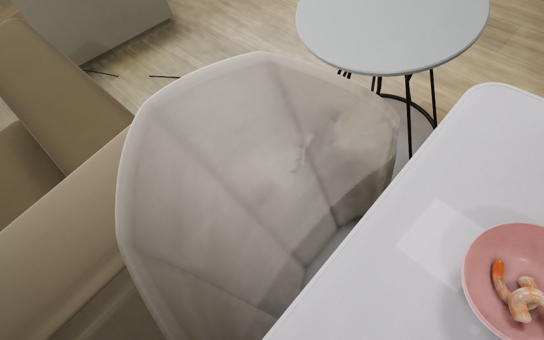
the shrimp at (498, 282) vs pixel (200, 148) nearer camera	The shrimp at (498, 282)
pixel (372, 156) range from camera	65.0 cm
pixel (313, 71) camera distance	53.2 cm
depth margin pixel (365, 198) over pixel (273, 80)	22.3 cm
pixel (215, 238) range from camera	52.6 cm
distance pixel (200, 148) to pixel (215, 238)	12.8 cm
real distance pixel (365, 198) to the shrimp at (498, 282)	34.8 cm
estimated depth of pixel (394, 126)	58.7 cm
